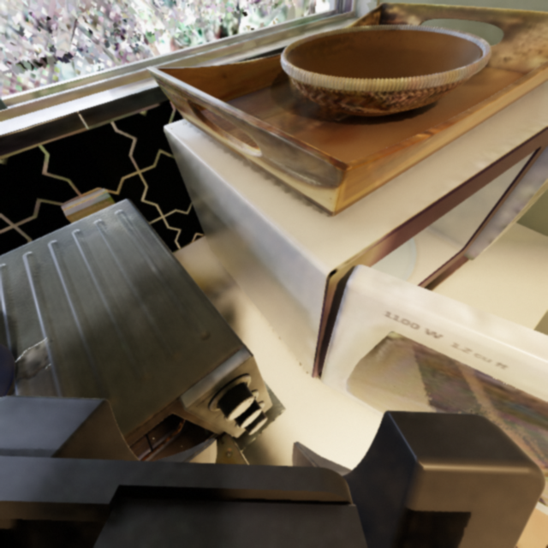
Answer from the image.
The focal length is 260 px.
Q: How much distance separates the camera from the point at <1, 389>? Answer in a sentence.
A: It's roughly 20 cm from the lens.
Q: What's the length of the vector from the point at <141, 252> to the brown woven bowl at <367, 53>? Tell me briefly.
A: Estimated: 46 cm.
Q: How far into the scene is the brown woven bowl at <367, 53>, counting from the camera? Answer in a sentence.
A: The camera is 41 cm from the brown woven bowl at <367, 53>.
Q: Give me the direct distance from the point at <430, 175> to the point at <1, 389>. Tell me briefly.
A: approx 43 cm
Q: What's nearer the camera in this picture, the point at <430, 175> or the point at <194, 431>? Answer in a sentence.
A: That would be the point at <430, 175>.
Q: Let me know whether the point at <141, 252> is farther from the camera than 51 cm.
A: no
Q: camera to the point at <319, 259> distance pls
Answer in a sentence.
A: It's about 21 cm away.
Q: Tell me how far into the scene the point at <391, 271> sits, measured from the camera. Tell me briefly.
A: Depth: 49 cm.
